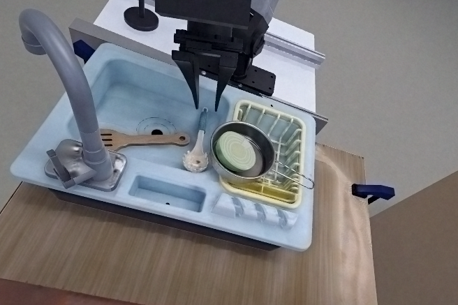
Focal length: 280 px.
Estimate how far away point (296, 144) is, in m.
0.517
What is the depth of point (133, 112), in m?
0.485
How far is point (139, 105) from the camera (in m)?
0.497
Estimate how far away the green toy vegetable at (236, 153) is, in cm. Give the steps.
Actual span ≈ 6.2 cm
Opposite edges: (220, 136), (251, 168)
Span in pixels = √((251 − 220)² + (168 − 136)²) = 45 px
Depth = focal length × actual span / span in pixels = 280 × 6.2 / 45 = 38.6 cm
